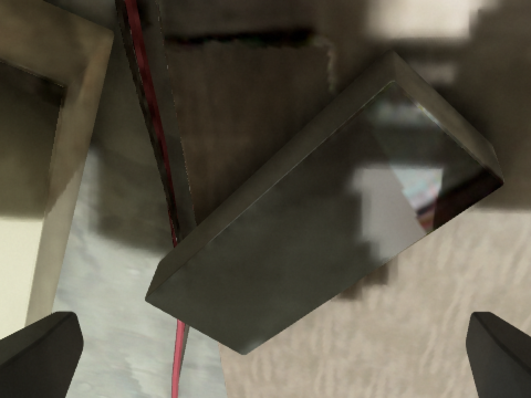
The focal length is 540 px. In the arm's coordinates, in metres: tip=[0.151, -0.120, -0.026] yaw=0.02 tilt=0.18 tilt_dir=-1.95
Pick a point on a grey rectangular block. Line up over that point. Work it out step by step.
Grey rectangular block: at (324, 221)
Where the gripper would land: (290, 213)
Error right in the image ≈ 0.010 m
Error up in the image ≈ -0.003 m
Image right, in the arm's axes = (cos(yaw), sin(yaw)) = (cos(0.02), sin(0.02)) = (1.000, 0.020)
Image up, in the arm's axes = (-sin(yaw), cos(yaw)) = (-0.020, 1.000)
Move = error right × image right + error up × image up = 0.010 × (1.000, 0.020) + (-0.003) × (-0.020, 1.000) = (0.010, -0.003) m
Goal = tip + move = (0.151, -0.120) + (0.010, -0.003) = (0.161, -0.123) m
Length of the move = √(0.010² + (-0.003)²) = 0.010 m
Already lined up (within 0.02 m)? 0.010 < 0.02, so yes
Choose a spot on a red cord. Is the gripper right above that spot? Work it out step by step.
Red cord: at (149, 95)
Where the gripper would land: (290, 213)
Error right in the image ≈ -0.048 m
Error up in the image ≈ 0.014 m
Image right, in the arm's axes = (cos(yaw), sin(yaw)) = (cos(0.02), sin(0.02)) = (1.000, 0.020)
Image up, in the arm's axes = (-sin(yaw), cos(yaw)) = (-0.020, 1.000)
Move = error right × image right + error up × image up = -0.048 × (1.000, 0.020) + 0.014 × (-0.020, 1.000) = (-0.048, 0.013) m
Goal = tip + move = (0.151, -0.120) + (-0.048, 0.013) = (0.103, -0.107) m
Length of the move = √((-0.048)² + 0.013²) = 0.050 m
Lined up (within 0.02 m)? 0.050 ≥ 0.02, so no
